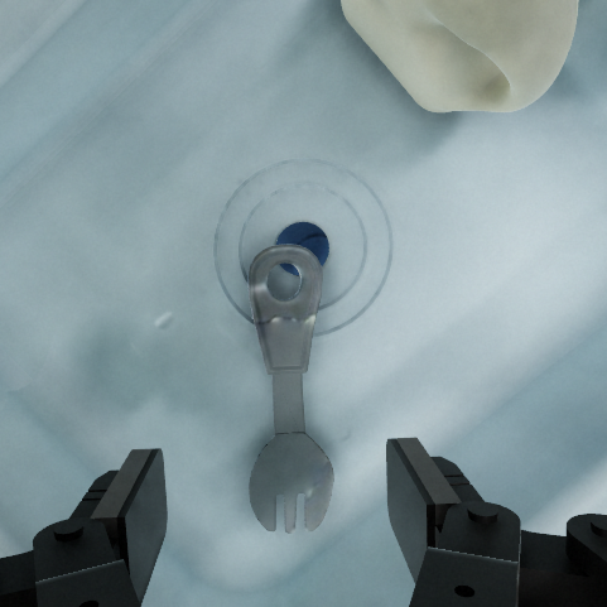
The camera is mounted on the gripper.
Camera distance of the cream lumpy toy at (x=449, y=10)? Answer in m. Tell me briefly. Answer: Along the camera's viewing axis, the cream lumpy toy at (x=449, y=10) is 0.122 meters out.
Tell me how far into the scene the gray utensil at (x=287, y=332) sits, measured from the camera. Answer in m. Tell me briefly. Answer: The depth of the gray utensil at (x=287, y=332) is 0.208 meters.
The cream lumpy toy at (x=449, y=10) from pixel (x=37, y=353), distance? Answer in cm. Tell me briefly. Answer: Straight-line distance, the cream lumpy toy at (x=449, y=10) to pixel (x=37, y=353): 16.2 centimeters.
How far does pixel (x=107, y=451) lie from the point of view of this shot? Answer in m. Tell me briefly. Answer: The camera is separated from pixel (x=107, y=451) by 0.211 meters.
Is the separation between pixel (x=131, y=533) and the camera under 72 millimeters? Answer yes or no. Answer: No
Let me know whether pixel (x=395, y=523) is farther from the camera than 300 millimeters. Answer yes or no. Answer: No
